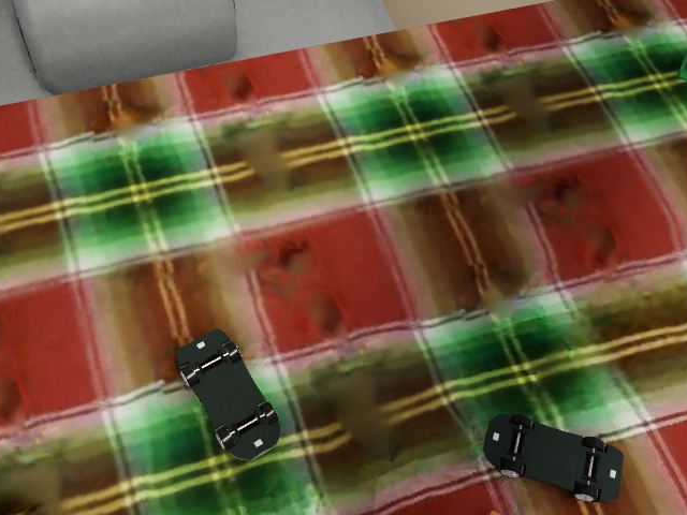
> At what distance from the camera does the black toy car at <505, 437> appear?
376 millimetres
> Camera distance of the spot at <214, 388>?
378 millimetres
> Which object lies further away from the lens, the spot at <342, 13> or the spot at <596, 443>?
the spot at <342, 13>
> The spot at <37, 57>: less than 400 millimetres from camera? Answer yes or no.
no
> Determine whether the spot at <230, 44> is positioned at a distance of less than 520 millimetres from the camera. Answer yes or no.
no
